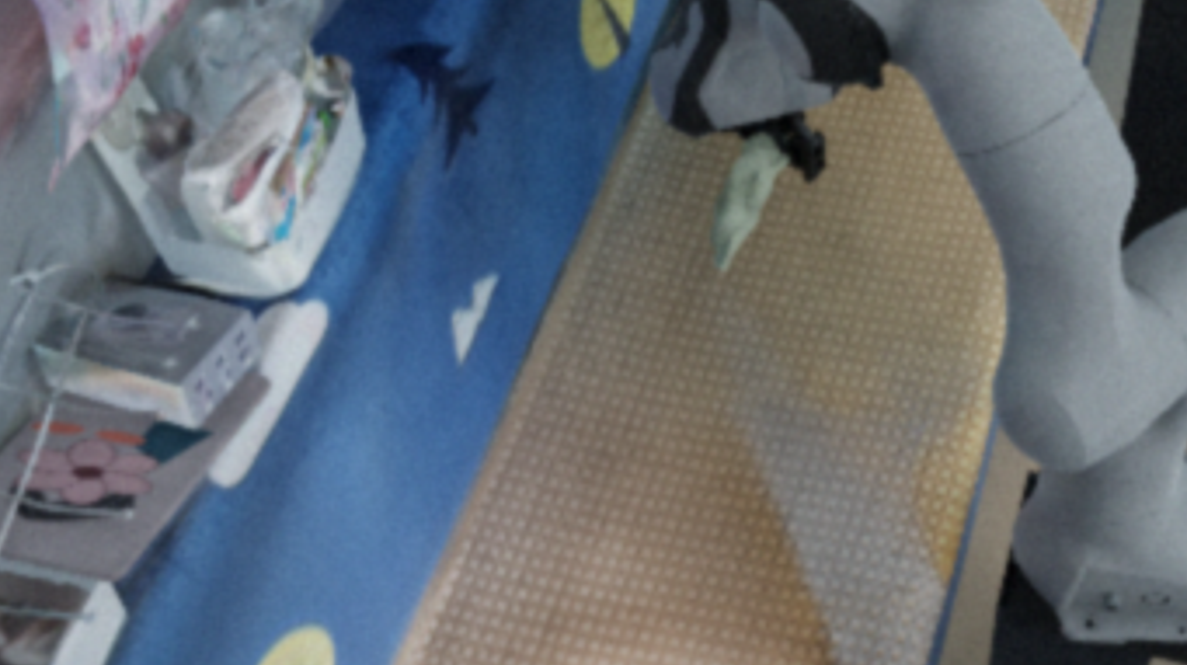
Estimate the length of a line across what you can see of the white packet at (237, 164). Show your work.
Actual size ≈ 13.0 cm
Edge pixels: (220, 246), (255, 84)
Size in pixels = √((255 − 220)² + (246 − 84)²) = 166 px
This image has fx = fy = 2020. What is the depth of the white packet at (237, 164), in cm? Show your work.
Distance = focal length × actual size ÷ size in pixels = 2020 × 13.0 ÷ 166 = 158.2 cm
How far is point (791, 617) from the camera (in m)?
1.94
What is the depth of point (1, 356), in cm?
149.5
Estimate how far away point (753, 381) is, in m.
2.09
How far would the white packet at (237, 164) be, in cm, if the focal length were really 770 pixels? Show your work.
Distance = focal length × actual size ÷ size in pixels = 770 × 13.0 ÷ 166 = 60.3 cm
